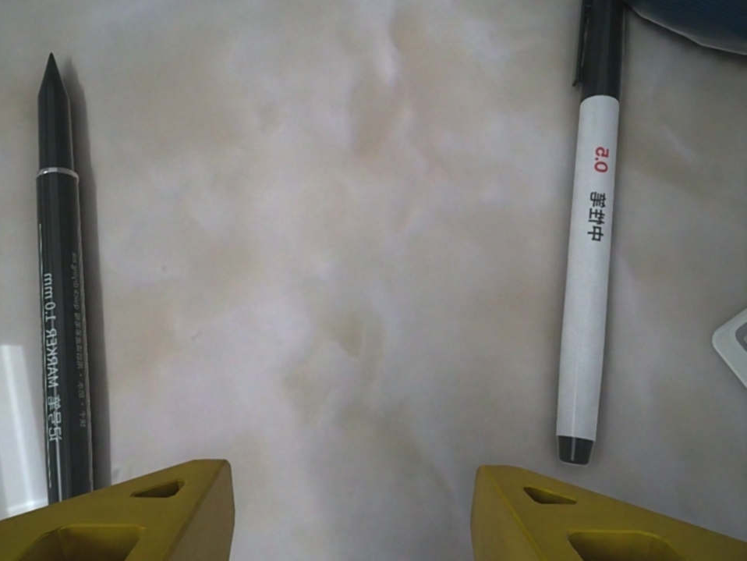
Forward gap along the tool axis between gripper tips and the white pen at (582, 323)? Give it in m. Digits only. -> 0.062
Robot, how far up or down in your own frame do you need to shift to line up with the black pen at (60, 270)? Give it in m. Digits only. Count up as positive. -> 0.002
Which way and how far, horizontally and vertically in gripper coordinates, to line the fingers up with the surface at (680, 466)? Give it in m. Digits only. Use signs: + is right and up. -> 0.080, -0.038
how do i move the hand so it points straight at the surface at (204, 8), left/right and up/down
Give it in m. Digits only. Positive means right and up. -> -0.047, 0.060
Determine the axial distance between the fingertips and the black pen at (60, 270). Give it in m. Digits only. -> 0.072
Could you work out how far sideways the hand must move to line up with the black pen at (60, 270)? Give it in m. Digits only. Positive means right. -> -0.075
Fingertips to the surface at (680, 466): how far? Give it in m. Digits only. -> 0.100
